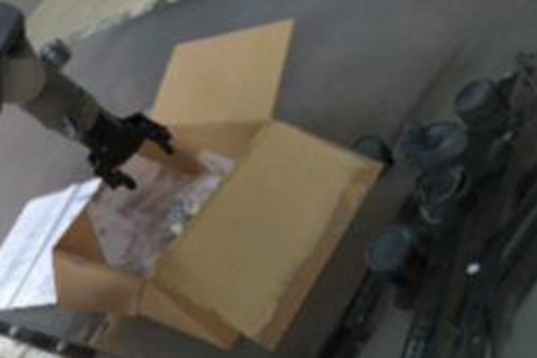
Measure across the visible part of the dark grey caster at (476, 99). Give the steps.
Actual size ~ 5.5 cm
Endpoints: (465, 85), (497, 125)
Size in the image = sqrt((497 - 465)**2 + (125 - 85)**2) = 51 px
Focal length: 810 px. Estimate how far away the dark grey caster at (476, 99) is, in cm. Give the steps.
Distance from the camera = focal length * actual size / size in the image = 810 * 5.5 / 51 = 87.4 cm
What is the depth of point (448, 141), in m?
0.796
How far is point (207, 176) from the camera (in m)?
1.201
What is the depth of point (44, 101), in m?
0.834
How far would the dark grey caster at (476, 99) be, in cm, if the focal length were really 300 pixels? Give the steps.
Distance from the camera = focal length * actual size / size in the image = 300 * 5.5 / 51 = 32.4 cm
